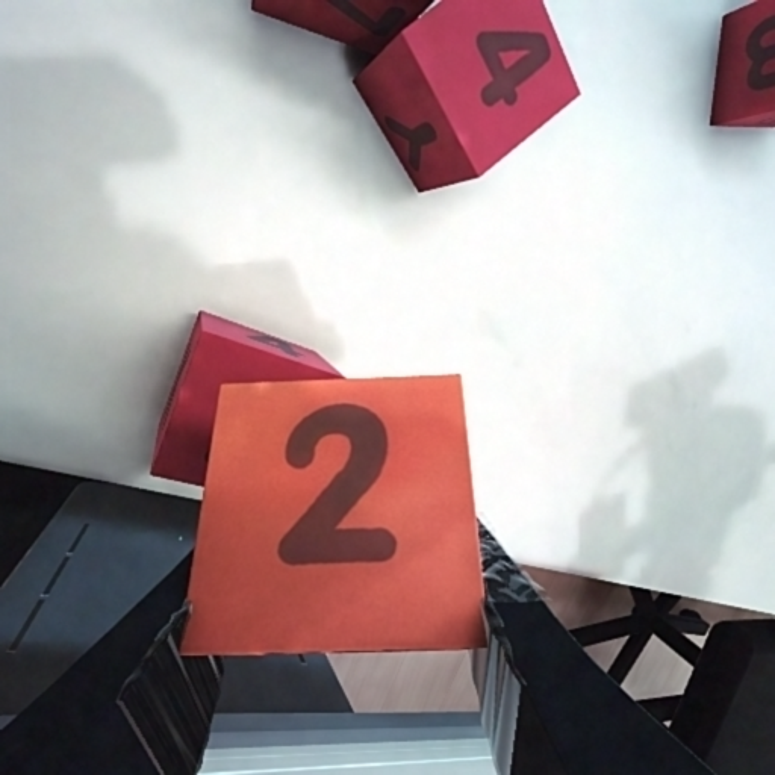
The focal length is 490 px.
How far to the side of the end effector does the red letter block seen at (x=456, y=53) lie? right 0.031 meters
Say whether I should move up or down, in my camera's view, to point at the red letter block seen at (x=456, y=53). up
